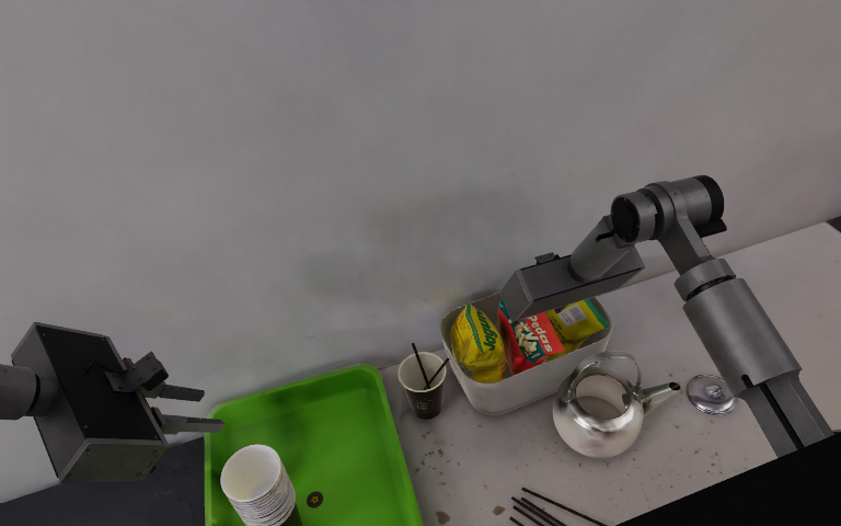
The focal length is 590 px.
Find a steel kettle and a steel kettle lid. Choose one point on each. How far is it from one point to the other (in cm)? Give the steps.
Steel kettle: at (594, 409), depth: about 92.0 cm
Steel kettle lid: at (709, 391), depth: about 90.9 cm
Gap in the image plane: about 17.5 cm
Depth gap = 92.0 - 90.9 = 1.1 cm
Total distance = sqrt(gap in the image plane^2 + depth gap^2) = sqrt(17.5^2 + 1.1^2) = 17.5 cm
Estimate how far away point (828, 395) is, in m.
0.91
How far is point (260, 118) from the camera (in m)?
0.67
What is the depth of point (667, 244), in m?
0.60
